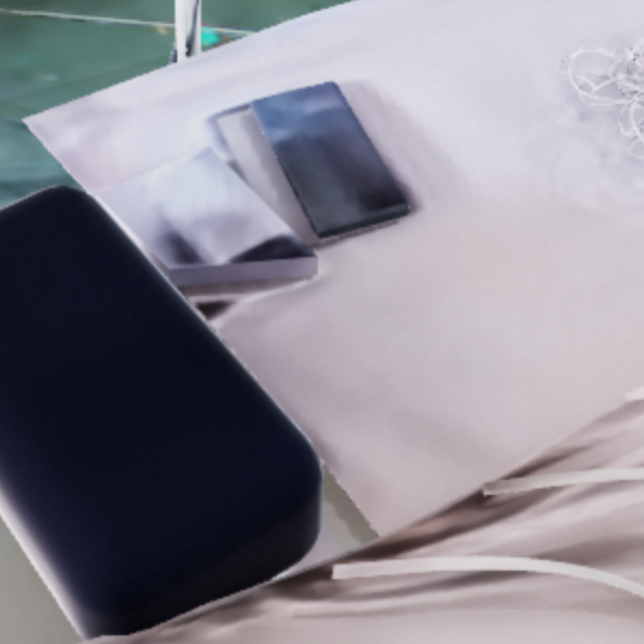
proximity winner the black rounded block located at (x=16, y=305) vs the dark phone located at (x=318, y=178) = The black rounded block
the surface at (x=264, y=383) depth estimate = 80 cm
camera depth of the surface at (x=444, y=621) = 61 cm
